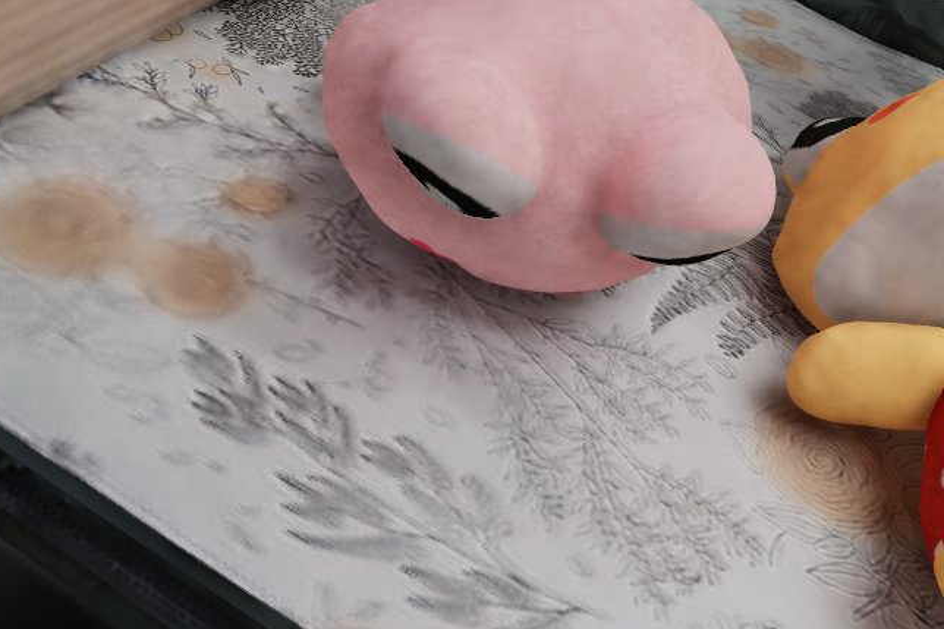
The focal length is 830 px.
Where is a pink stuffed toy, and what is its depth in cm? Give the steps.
Pixel: (529, 47)
Opposite edges: (396, 233), (700, 7)
Apparent size = √((700 - 396)² + (233 - 7)²) = 379 px
True size ≈ 9.1 cm
Depth = focal length · true size / apparent size = 830 · 9.1 / 379 = 19.9 cm
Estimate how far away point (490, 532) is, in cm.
18.7
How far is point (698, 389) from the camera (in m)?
0.231
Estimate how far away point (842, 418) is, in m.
0.216
